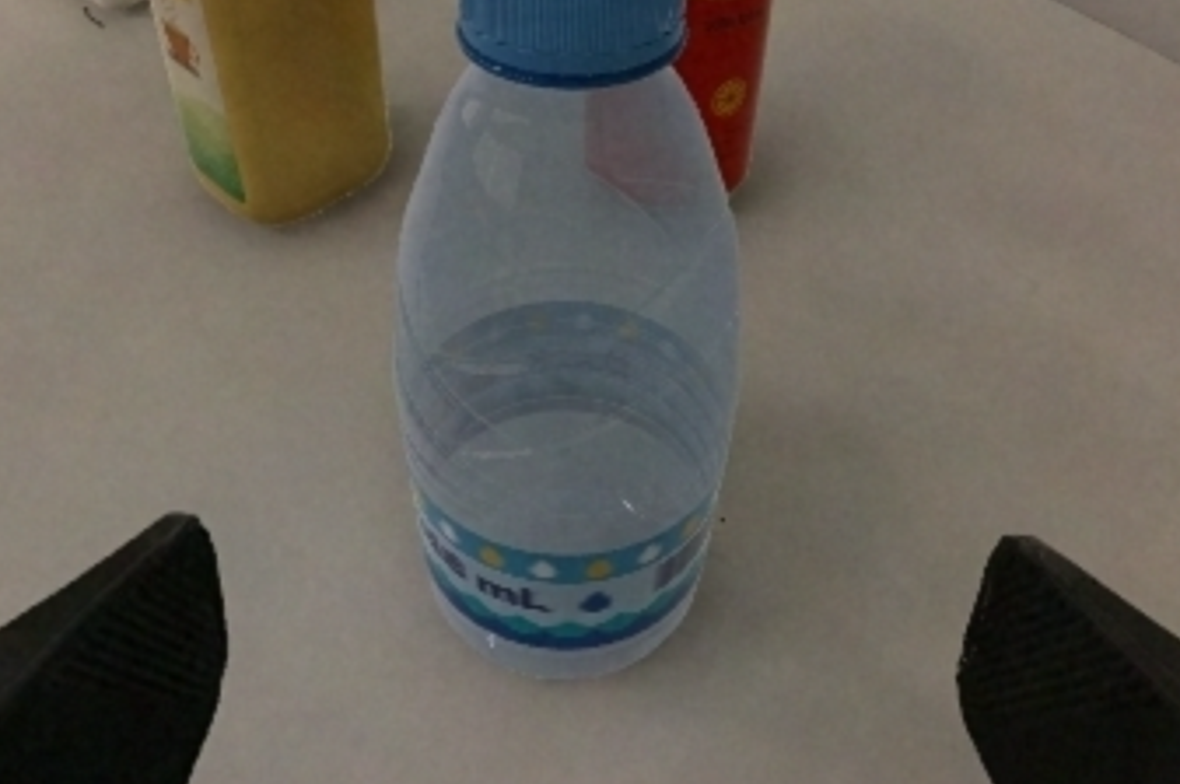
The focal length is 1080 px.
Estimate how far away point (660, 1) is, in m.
0.13
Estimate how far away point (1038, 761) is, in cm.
10.2
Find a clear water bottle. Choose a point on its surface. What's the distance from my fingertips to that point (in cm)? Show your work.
Where the fingertips would meet: at (596, 614), depth ≈ 12.3 cm
Clear water bottle: at (512, 295), depth ≈ 15.5 cm
Forward = object depth − fingertip depth = 15.5 − 12.3 = 3.2 cm
Right of the fingertips ≈ -1.0 cm
Down from the fingertips ≈ -4.0 cm
Straight-line distance = √(forward² + right² + down²) = √(3.2² + (-1.0)² + (-4.0)²) = 5.2 cm
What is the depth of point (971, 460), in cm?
28.1
